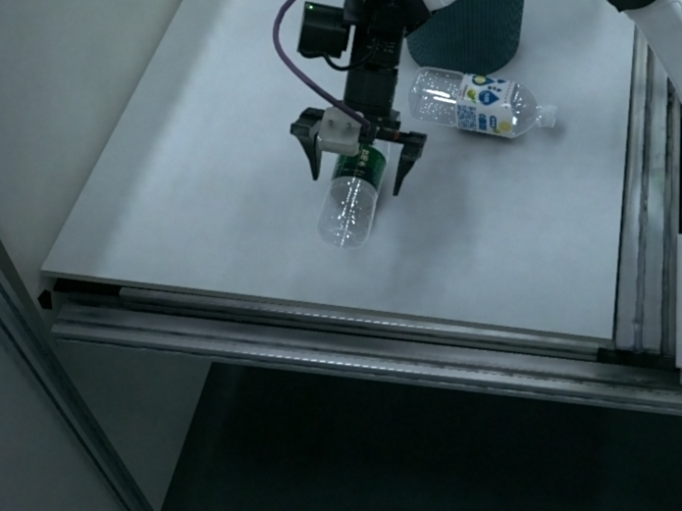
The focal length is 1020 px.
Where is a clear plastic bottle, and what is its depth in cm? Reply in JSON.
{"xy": [501, 103], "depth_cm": 133.8}
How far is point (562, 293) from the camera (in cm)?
121.1
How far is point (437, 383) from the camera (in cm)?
120.6
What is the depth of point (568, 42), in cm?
150.4
